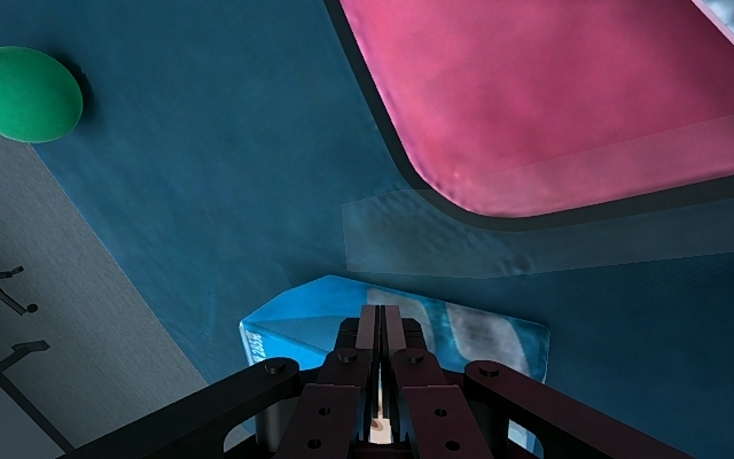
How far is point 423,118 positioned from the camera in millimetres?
162

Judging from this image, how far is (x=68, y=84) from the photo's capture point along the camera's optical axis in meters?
0.23

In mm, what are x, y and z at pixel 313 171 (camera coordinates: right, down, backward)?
(-26, -28, -204)

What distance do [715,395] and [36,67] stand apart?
354 millimetres

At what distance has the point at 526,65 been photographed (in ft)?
0.45

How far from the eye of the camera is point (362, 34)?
0.16 meters

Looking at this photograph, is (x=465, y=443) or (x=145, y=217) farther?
(x=145, y=217)

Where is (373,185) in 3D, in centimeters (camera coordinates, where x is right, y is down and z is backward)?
(0.3, -2.0, -19.3)

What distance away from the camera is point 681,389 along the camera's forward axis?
0.18 m

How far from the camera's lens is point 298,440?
0.237ft

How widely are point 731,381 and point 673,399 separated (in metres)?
0.02

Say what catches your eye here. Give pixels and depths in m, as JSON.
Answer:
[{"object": "blue cloth", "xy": [461, 233], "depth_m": 0.183}]

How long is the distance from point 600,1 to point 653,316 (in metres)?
0.12

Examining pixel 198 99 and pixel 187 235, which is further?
pixel 187 235

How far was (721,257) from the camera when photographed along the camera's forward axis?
14.6 centimetres

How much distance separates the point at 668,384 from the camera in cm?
18.0

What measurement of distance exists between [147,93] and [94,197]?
0.394ft

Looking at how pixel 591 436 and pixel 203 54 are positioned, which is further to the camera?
pixel 203 54
